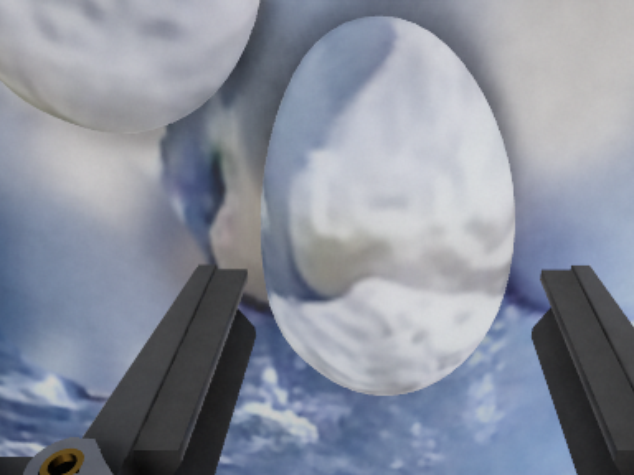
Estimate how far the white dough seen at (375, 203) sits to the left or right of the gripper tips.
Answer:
0.5cm to the left
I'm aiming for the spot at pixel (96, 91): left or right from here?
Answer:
left
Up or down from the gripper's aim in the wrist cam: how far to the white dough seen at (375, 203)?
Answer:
1.9cm up
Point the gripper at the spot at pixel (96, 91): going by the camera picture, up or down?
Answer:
up
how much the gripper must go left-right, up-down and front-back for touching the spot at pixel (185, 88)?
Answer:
5.2cm to the left, 4.9cm up, 1.4cm forward
